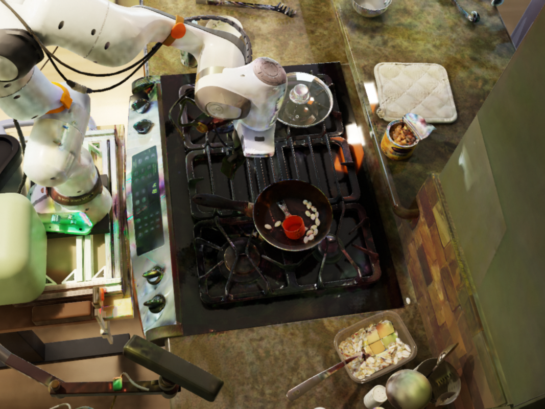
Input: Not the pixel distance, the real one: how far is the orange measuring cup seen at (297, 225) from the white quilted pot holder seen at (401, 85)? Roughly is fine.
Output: 0.5 m
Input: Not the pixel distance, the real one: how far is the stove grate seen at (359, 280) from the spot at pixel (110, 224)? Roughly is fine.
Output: 0.7 m
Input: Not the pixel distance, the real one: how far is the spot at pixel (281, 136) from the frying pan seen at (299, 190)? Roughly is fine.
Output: 0.2 m
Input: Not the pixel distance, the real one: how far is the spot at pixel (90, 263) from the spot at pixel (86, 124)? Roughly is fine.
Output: 0.4 m
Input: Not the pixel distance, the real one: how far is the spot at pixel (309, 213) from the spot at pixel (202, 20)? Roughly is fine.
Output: 0.8 m
